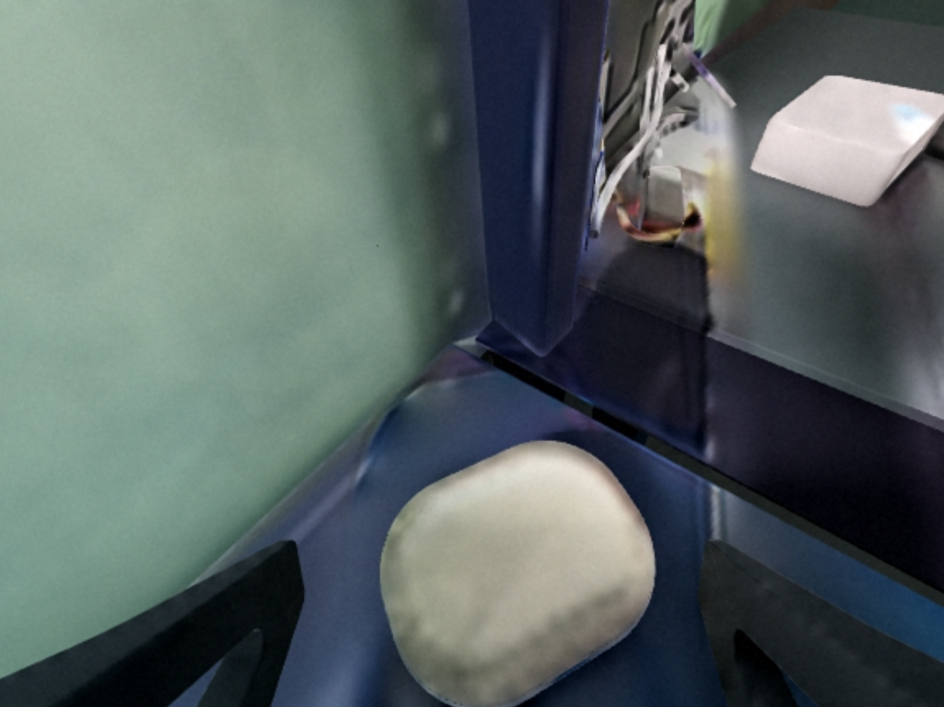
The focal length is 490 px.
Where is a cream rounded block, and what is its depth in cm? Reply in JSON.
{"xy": [578, 553], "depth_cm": 10.2}
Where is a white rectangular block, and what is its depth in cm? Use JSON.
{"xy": [879, 134], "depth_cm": 21.7}
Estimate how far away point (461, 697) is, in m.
0.091
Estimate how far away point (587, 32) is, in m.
0.106
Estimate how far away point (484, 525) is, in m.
0.106
